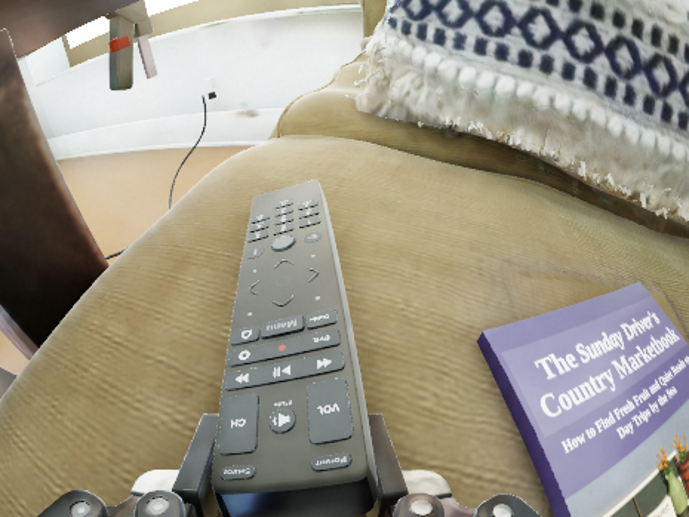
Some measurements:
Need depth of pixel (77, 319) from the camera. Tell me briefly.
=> I'd say 158 millimeters.
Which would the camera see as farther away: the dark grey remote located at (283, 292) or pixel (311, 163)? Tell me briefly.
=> Pixel (311, 163).
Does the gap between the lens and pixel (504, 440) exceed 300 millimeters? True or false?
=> False.
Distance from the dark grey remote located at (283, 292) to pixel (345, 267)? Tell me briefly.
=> Roughly 65 millimeters in a straight line.
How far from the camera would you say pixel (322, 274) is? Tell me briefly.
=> About 137 millimeters.
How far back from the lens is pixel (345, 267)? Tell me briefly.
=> Approximately 193 millimeters.
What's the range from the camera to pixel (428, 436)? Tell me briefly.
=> The depth is 126 millimeters.
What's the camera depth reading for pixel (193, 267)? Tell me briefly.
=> Around 186 millimeters.
